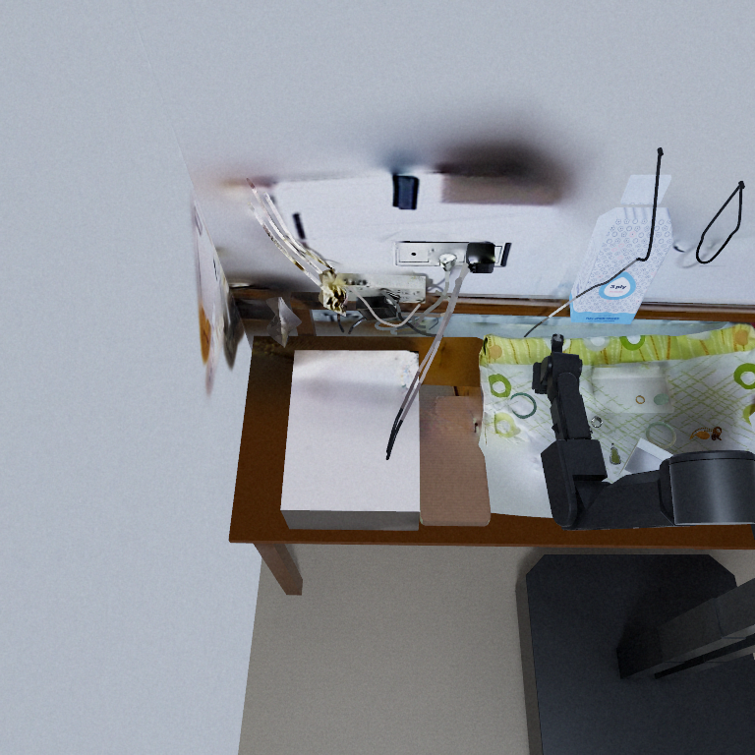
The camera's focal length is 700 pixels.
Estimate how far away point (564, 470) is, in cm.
138.4
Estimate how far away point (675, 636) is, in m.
1.54
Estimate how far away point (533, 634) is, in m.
1.98
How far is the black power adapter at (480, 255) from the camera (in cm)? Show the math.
Real size: about 6.9 cm
Edges: (480, 243), (480, 273)
Size in pixels = 273 - 243 = 30 px
Distance from the camera = focal length * real size / size in pixels = 700 * 6.9 / 30 = 161.0 cm
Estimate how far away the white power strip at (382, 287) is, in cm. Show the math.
Real size: about 20.6 cm
Edges: (341, 286), (425, 289)
Size in pixels = sqrt((425 - 341)^2 + (289 - 286)^2) = 84 px
Distance from the camera = focal length * real size / size in pixels = 700 * 20.6 / 84 = 171.7 cm
